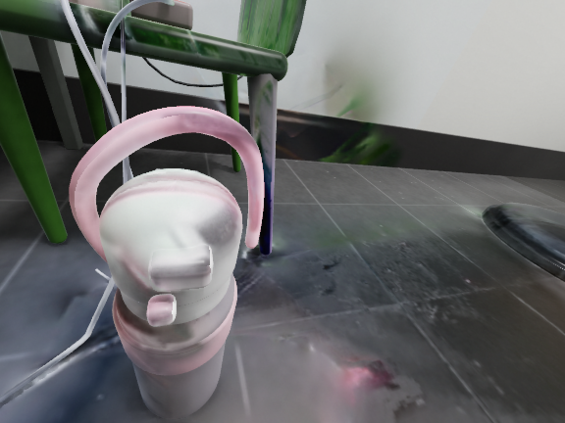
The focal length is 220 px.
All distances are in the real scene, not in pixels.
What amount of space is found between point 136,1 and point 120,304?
229mm

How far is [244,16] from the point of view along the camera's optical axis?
1.322ft

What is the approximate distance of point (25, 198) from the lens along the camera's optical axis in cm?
35.8

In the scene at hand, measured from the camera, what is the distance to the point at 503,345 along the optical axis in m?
0.407

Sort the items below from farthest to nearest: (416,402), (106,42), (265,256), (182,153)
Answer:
(182,153) → (265,256) → (416,402) → (106,42)

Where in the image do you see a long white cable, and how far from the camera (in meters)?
(78,344), 0.208 meters

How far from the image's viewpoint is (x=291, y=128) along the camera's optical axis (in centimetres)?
79.4

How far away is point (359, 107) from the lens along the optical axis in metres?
0.861

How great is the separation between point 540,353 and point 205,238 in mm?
588

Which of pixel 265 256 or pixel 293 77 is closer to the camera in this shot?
pixel 265 256

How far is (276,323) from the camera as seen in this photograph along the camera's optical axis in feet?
1.035

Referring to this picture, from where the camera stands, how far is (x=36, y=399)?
0.585 feet

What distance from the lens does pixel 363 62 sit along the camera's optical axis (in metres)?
0.766

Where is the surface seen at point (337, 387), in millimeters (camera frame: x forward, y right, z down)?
(276, 61, 214)

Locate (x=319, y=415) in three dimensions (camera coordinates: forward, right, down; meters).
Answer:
(0.247, 0.035, 0.225)

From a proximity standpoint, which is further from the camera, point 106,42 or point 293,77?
point 293,77

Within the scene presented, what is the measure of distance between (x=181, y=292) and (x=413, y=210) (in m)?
0.796

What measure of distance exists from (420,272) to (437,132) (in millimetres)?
830
